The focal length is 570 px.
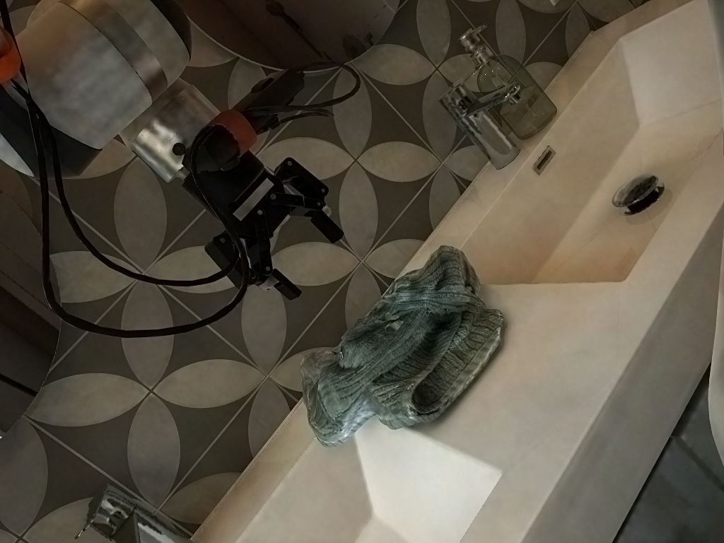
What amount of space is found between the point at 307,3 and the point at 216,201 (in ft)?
1.476

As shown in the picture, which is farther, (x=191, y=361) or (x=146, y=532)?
(x=191, y=361)

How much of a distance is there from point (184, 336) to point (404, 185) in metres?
0.410

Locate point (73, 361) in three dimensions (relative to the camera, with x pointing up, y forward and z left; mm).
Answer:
(-115, 720, 367)

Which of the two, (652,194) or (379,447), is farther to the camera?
(652,194)

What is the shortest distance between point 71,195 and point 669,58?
2.927 ft

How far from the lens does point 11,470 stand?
0.690 metres

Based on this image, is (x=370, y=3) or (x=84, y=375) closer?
(x=84, y=375)

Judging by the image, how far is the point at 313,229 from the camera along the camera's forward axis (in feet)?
2.798

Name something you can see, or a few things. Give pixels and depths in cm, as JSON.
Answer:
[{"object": "blue-green towel", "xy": [358, 384], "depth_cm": 60.4}, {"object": "chrome tap handle", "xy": [453, 98], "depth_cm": 86.9}]

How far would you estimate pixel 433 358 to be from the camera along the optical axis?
2.010ft

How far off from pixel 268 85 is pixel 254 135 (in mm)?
61

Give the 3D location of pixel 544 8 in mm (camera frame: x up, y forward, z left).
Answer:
(484, 1043, -335)

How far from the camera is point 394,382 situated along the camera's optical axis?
58.3 cm

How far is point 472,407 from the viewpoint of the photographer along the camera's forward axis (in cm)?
51.6

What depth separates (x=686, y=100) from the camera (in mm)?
868

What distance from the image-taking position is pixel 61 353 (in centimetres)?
71.6

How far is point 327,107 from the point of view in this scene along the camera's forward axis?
86.9cm
